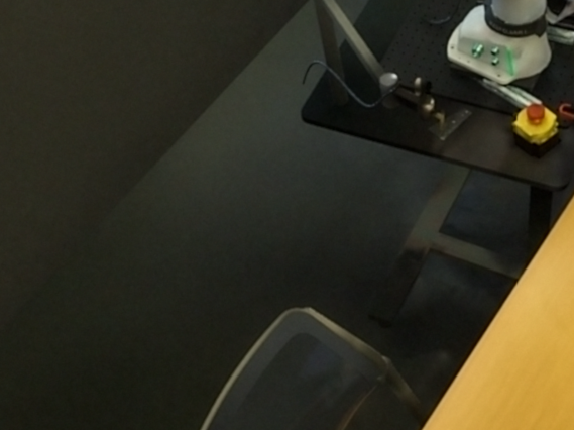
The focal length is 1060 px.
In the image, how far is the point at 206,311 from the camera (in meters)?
3.198

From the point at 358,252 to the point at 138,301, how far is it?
67.8cm

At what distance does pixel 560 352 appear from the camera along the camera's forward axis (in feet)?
5.893

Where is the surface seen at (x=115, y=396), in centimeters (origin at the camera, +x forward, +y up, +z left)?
(307.3, -51.7, 48.5)

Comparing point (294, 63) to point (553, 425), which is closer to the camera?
point (553, 425)

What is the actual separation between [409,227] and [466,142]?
1.033 meters

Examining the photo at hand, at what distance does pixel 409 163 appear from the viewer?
341.7cm

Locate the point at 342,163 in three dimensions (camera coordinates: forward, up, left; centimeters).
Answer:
(346.3, 16.8, -18.1)

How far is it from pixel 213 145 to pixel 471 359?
1929mm

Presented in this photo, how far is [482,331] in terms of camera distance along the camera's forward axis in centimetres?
299.1

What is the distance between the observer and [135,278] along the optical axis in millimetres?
3319

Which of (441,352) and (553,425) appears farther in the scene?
(441,352)

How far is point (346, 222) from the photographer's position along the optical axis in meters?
3.312

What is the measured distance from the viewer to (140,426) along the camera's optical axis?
2.998 metres

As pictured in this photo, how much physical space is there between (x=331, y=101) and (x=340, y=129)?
0.268ft

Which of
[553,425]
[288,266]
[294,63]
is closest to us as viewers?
[553,425]

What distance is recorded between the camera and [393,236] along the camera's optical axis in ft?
10.658
